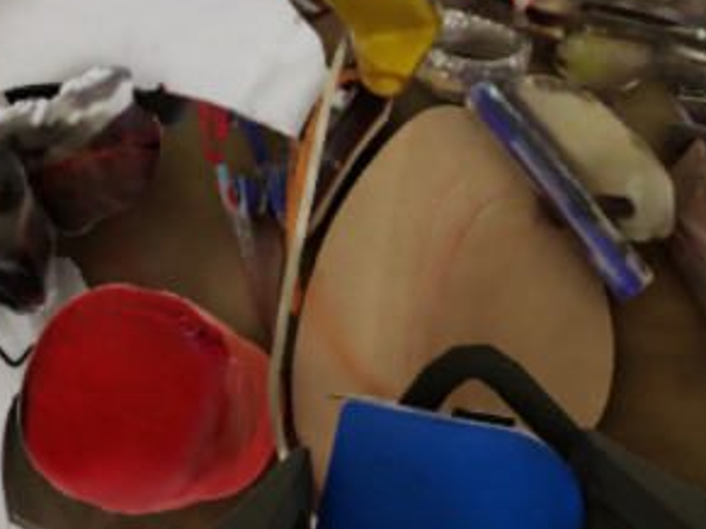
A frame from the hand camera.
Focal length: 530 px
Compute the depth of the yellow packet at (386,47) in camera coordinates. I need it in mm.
Looks like 211 mm.
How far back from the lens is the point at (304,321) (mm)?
Around 225 mm.
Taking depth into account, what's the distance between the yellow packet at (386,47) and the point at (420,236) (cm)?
I'd say 8.4 cm.
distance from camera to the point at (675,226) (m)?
0.226 m or so.
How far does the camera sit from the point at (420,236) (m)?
About 0.234 m from the camera.
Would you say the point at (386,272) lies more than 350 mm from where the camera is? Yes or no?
No
